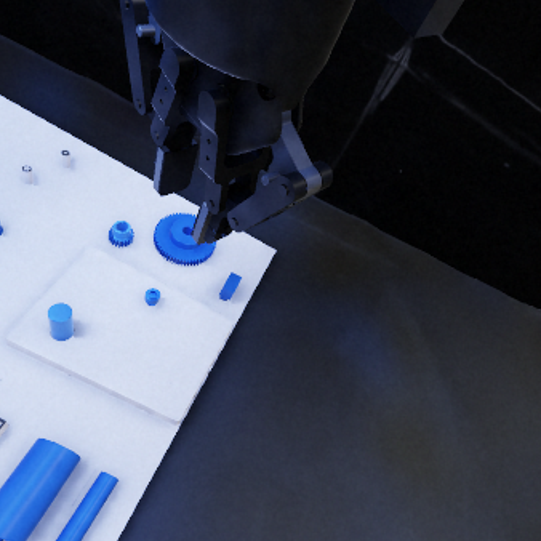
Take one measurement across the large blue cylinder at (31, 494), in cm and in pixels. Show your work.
Actual size: about 3.2 cm
Edge pixels: (8, 477), (47, 507)
Size in the image = sqrt((47 - 8)^2 + (507 - 477)^2) = 49 px
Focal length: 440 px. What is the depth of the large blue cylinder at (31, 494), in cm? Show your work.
Distance from the camera = focal length * actual size / size in the image = 440 * 3.2 / 49 = 28.7 cm
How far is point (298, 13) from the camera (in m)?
0.143
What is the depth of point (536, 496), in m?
0.495
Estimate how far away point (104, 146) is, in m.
0.493
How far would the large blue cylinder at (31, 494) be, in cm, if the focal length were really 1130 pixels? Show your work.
Distance from the camera = focal length * actual size / size in the image = 1130 * 3.2 / 49 = 73.8 cm
